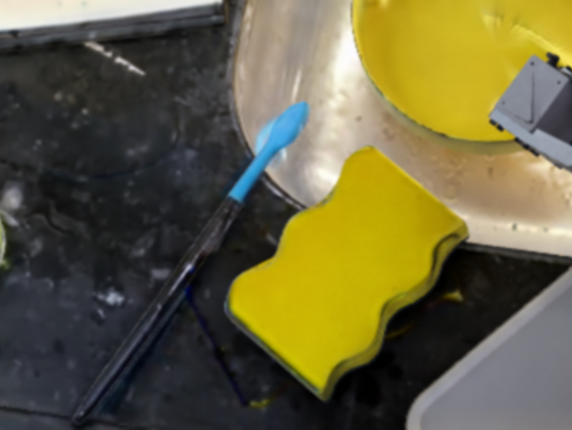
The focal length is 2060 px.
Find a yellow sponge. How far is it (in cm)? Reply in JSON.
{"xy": [332, 316], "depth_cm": 98.1}
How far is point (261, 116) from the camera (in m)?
1.112
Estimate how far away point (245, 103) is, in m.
1.079
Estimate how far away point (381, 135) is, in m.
1.210
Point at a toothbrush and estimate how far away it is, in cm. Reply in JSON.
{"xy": [222, 218], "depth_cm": 101.8}
